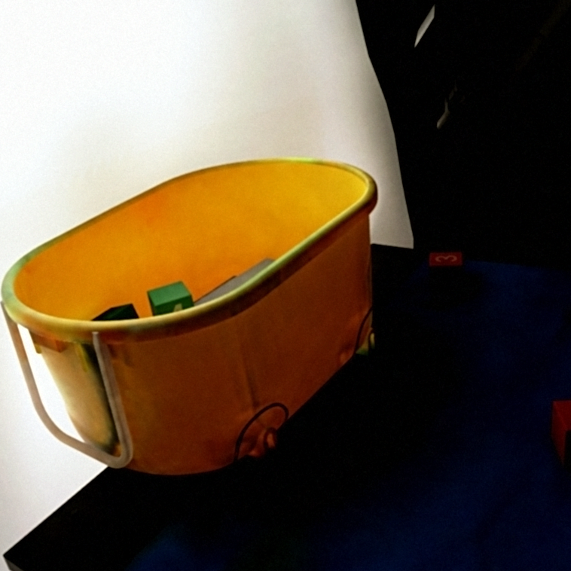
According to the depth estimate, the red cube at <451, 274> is 0.61 m from the camera.
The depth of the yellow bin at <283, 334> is 0.44 m.
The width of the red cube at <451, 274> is 0.03 m.
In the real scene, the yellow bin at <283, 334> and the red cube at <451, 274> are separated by 0.24 m, point to point.
